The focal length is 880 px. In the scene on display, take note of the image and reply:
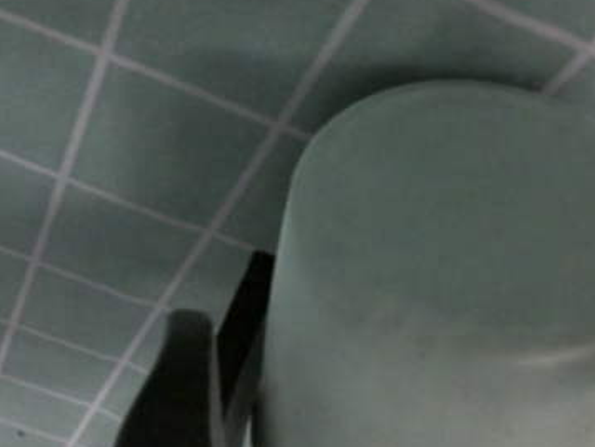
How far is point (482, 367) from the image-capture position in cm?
12.9

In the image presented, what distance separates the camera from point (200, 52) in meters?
0.172

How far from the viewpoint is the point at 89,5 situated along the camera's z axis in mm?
166

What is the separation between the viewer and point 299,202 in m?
0.145

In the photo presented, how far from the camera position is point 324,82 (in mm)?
173

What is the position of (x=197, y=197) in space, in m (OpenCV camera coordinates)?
(-0.024, -0.006, 0.210)

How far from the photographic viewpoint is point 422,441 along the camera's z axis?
144 millimetres

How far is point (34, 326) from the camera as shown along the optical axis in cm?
28.5

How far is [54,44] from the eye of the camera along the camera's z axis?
0.578 ft

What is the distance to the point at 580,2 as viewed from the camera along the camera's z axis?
5.88 inches
